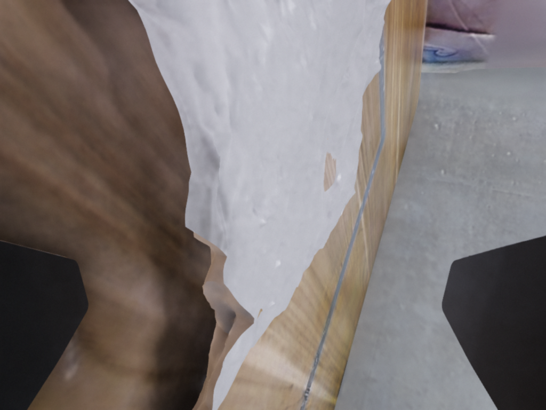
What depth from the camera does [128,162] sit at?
10.0cm

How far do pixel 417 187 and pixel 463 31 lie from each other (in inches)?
9.29

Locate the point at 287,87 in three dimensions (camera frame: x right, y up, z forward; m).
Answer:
(0.005, 0.043, 0.151)

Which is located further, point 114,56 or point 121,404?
point 121,404

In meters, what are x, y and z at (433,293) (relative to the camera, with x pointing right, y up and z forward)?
(0.226, -0.124, 0.582)

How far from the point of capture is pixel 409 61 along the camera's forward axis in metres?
0.520

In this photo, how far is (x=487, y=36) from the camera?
59.5 centimetres

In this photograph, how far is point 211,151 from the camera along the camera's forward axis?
0.097 meters

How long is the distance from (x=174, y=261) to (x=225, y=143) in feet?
0.132

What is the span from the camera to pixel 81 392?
4.00 inches

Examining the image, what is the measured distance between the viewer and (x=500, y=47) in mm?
610

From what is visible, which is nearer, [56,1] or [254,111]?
[56,1]

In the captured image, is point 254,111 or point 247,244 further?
point 247,244

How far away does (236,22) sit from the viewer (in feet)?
0.408

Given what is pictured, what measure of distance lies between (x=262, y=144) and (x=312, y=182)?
0.267 ft

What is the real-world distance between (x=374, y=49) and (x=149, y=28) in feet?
0.823

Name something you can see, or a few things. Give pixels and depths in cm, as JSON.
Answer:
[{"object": "crumpled sheet", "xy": [253, 95], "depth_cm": 13.8}]

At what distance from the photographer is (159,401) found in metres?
0.136
